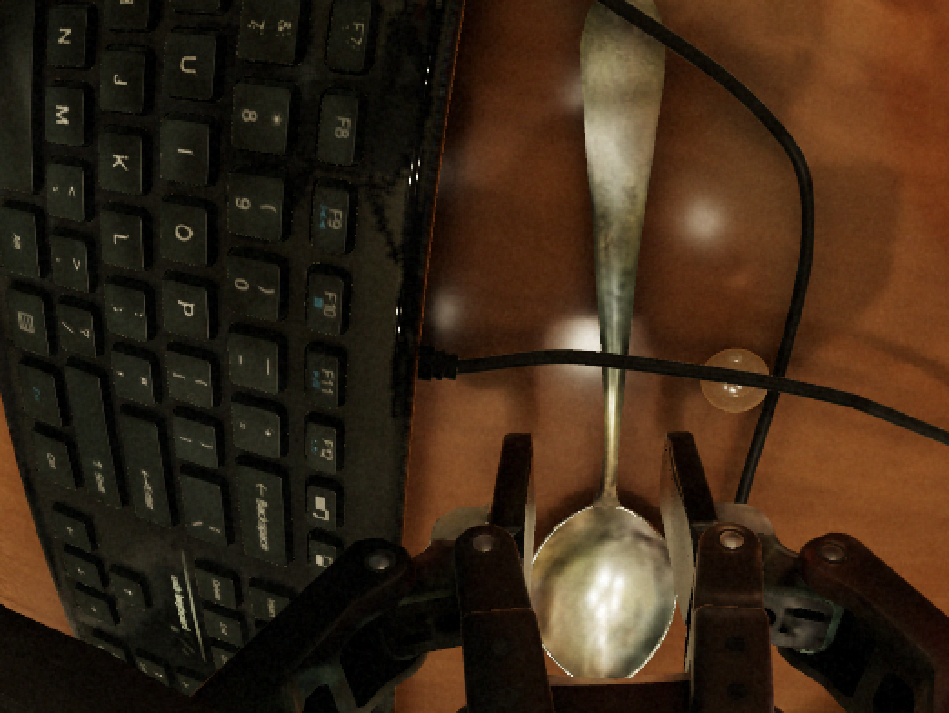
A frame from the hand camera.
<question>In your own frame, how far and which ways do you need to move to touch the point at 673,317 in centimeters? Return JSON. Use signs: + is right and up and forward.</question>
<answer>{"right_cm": 1.9, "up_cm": 3.2, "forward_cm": 1.6}</answer>
